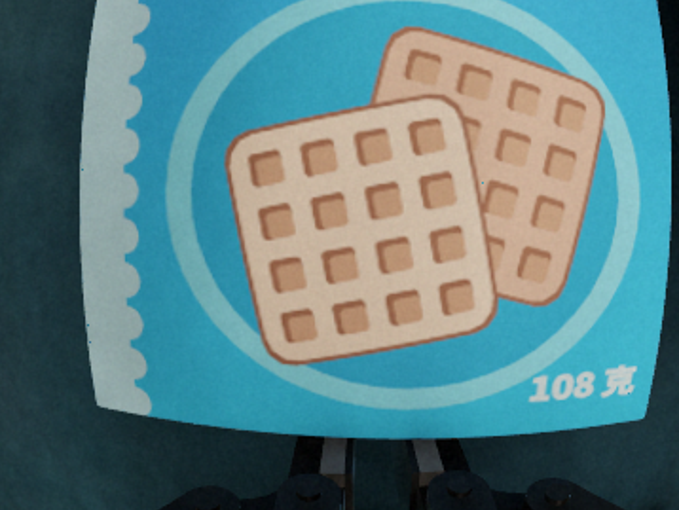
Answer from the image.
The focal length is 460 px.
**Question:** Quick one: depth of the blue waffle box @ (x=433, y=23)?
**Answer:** 8.3 centimeters

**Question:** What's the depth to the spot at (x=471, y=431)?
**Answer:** 9.5 centimeters

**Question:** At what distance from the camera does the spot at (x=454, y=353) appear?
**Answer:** 9.2 centimeters

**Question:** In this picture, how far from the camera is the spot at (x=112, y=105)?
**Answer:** 8.9 centimeters

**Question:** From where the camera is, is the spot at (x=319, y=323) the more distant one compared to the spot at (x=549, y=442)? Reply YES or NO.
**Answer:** NO

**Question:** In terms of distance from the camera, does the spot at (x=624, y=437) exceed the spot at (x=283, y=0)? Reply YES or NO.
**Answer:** YES

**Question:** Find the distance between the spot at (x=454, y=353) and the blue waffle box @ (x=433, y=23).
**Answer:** 6.9 centimeters

